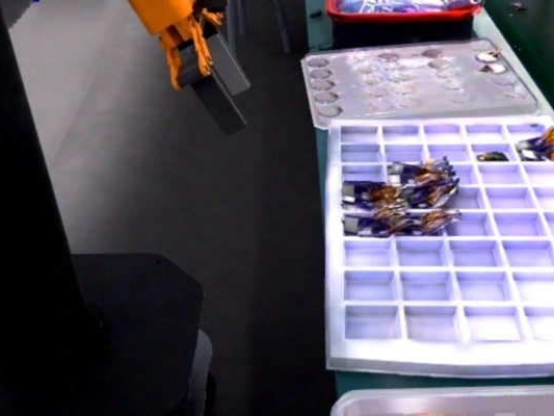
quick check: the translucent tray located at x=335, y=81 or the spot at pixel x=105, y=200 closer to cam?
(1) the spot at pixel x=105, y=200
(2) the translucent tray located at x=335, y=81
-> (2) the translucent tray located at x=335, y=81
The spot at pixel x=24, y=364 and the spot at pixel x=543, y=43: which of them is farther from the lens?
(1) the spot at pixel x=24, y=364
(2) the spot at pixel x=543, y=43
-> (2) the spot at pixel x=543, y=43
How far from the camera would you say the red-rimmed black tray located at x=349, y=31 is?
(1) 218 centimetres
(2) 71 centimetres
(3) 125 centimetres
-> (3) 125 centimetres
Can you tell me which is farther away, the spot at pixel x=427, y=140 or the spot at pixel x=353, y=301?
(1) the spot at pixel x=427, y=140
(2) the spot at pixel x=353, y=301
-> (1) the spot at pixel x=427, y=140
